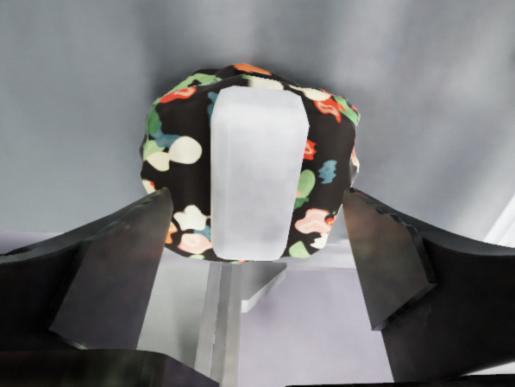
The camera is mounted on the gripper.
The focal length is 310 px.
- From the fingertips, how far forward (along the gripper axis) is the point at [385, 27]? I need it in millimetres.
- 89 millimetres.
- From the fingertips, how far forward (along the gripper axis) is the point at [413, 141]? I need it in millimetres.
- 67 millimetres.
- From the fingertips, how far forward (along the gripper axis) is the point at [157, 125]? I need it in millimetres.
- 27 millimetres.
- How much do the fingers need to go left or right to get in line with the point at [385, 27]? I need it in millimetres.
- Right: 74 millimetres.
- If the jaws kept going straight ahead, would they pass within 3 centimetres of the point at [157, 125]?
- No.
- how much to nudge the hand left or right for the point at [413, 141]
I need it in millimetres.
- Right: 110 millimetres.
